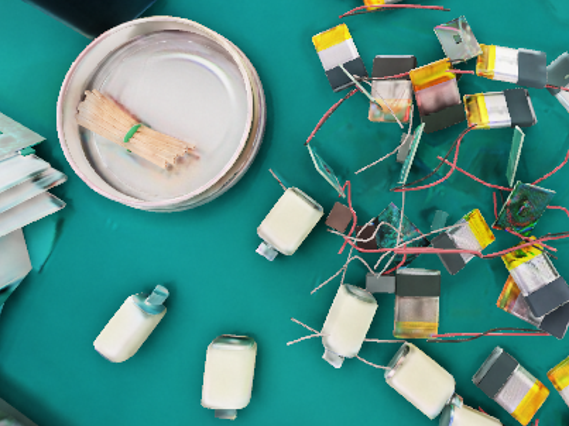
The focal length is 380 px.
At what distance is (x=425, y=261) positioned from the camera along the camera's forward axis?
17.4cm

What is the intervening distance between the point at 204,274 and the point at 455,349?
123mm

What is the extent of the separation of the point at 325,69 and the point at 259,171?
0.196 ft

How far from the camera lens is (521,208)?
0.152m

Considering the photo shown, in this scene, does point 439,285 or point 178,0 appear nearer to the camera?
point 439,285

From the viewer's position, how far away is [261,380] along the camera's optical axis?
0.194 m

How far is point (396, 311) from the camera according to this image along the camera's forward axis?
174mm

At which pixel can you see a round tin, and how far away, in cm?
[146,98], 20.5 cm

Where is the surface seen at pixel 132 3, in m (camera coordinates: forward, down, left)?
(0.197, -0.101, 0.068)

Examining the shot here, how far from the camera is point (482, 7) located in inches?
6.45

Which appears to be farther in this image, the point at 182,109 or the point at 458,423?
the point at 182,109

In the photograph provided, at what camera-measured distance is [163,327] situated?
206 mm

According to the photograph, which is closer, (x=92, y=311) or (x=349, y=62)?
(x=349, y=62)

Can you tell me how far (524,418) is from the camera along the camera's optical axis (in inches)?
6.32

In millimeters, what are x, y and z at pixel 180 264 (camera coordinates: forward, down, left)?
(203, 23, 44)

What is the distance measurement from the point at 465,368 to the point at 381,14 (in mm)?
176

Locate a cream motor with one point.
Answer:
(236, 391)

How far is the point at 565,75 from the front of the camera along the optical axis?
0.149 m

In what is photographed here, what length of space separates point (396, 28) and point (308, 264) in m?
0.124
